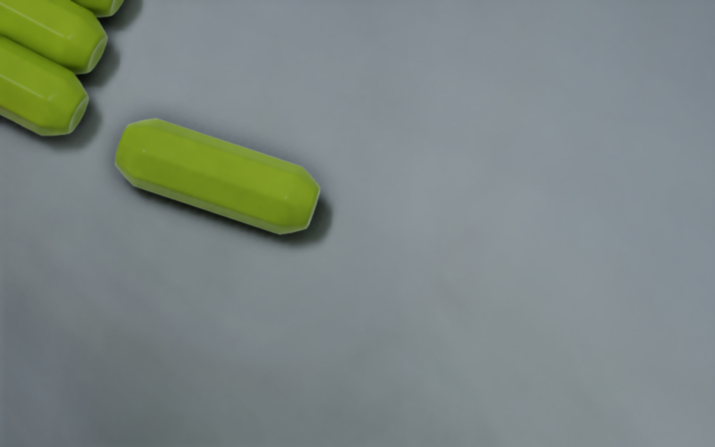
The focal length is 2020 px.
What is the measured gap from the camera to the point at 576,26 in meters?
0.55

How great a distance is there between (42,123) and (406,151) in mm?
95

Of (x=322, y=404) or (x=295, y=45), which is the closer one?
(x=322, y=404)

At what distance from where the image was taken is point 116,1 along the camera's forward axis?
1.744 ft

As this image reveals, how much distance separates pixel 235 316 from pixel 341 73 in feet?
0.24

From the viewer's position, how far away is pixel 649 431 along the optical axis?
510 millimetres

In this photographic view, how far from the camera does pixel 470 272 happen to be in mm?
521

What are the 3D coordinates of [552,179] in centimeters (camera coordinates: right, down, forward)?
(5.2, -1.2, 53.2)

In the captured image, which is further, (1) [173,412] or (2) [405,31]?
(2) [405,31]

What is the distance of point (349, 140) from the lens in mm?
531

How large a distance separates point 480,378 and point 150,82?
11.7 cm

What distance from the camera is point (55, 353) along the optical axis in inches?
19.87

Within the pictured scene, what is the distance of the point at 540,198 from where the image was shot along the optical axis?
0.53 metres

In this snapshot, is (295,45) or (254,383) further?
(295,45)

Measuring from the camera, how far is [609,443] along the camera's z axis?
508mm

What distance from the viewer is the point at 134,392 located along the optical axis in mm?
503

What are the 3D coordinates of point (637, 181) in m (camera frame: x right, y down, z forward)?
(0.074, -0.011, 0.534)

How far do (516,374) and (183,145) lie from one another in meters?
0.10

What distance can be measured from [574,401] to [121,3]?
0.16m

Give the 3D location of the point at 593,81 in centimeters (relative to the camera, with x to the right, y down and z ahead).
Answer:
(6.4, -3.8, 54.3)
